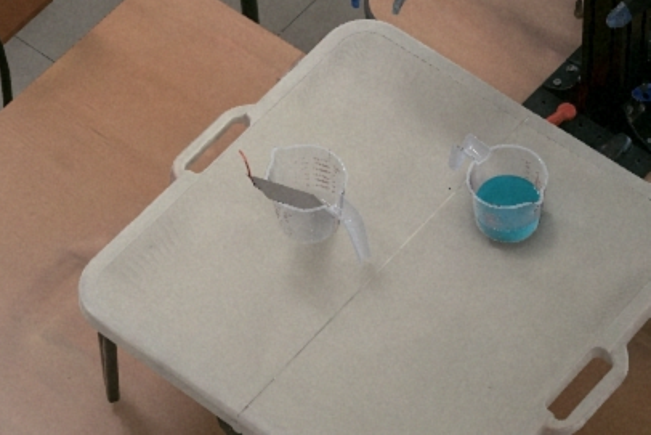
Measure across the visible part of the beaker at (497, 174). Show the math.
Physical size ≈ 10.5 cm
Opposite edges: (483, 232), (505, 144)
Size in pixels = sqrt((505 - 483)^2 + (232 - 144)^2) = 91 px
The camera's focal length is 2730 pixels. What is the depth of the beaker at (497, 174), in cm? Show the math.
Depth = focal length * physical size / size in pixels = 2730 * 10.5 / 91 = 315.0 cm
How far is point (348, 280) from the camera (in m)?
3.140
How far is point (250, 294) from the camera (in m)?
3.137
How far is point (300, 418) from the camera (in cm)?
303.3
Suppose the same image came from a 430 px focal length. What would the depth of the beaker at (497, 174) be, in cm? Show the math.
Depth = focal length * physical size / size in pixels = 430 * 10.5 / 91 = 49.6 cm
